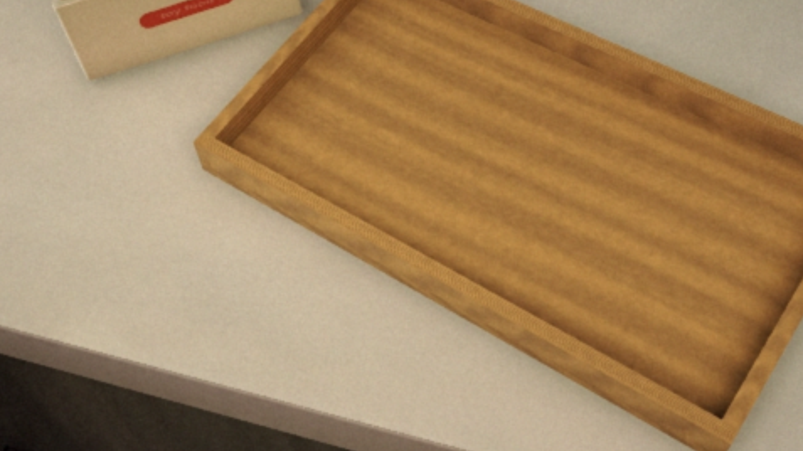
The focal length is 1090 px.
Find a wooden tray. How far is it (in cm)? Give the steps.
Pixel: (487, 307)
Opposite edges: (193, 141), (731, 444)
Size in pixels = √((731 - 193)² + (444 - 141)²) = 617 px
Real size ≈ 29.8 cm
Depth = focal length × real size / size in pixels = 1090 × 29.8 / 617 = 52.6 cm
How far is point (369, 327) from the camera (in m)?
0.53
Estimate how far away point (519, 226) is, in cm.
54.4
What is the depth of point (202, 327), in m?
0.54
